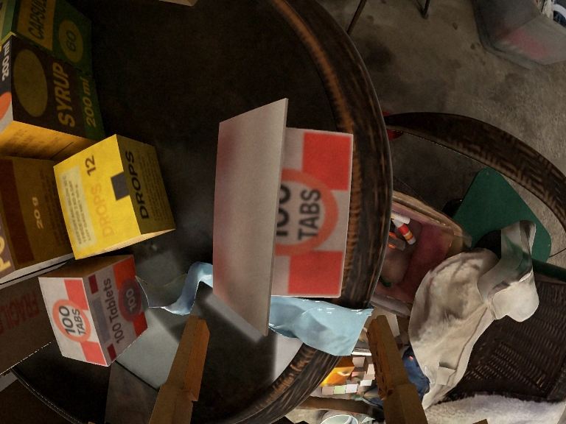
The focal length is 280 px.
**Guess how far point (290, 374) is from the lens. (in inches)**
11.2 in.

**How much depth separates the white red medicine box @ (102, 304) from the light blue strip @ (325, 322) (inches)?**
2.3 in.

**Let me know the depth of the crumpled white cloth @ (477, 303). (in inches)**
15.8 in.

